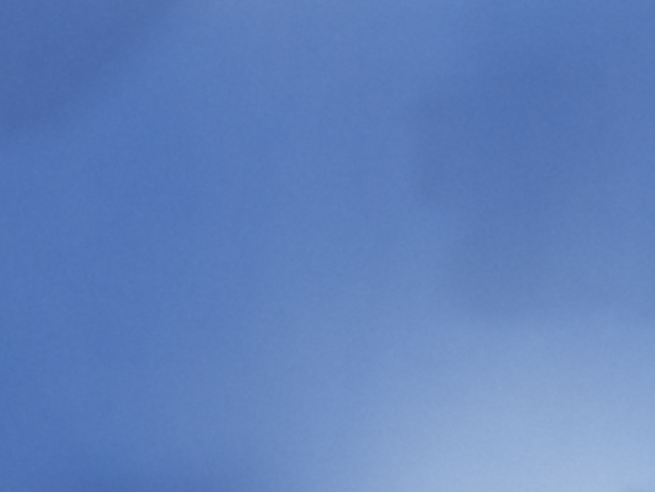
Query: What's the camera depth reading for the surface at (435, 123)? Use mm. Just the number.
Result: 121
Query: What's the camera depth reading for the surface at (620, 47)? Use mm. Just the number.
Result: 120
Query: What's the camera depth reading for the surface at (530, 471)? Use mm. Just the number.
Result: 138
Query: What's the camera depth reading for the surface at (230, 153)? Use mm. Just the number.
Result: 120
Query: What's the camera depth reading for the surface at (621, 27)? Use mm. Just the number.
Result: 119
Query: What's the camera depth reading for the surface at (557, 87)? Use mm. Just the number.
Result: 121
Query: What's the camera's distance to the surface at (219, 325)? Use mm. Just the number.
Result: 127
